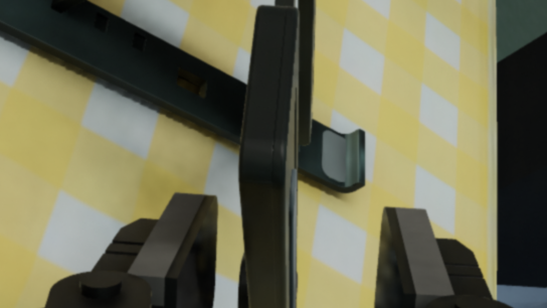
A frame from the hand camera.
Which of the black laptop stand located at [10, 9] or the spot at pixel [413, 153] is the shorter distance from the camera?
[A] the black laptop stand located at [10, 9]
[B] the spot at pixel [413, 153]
A

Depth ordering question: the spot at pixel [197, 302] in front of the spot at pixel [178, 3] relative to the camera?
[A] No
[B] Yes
B

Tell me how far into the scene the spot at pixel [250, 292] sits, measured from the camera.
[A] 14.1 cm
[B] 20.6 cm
A

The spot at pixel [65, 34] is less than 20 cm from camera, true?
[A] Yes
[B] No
B

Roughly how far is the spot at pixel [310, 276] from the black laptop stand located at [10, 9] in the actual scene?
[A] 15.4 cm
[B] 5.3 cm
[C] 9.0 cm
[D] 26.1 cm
A

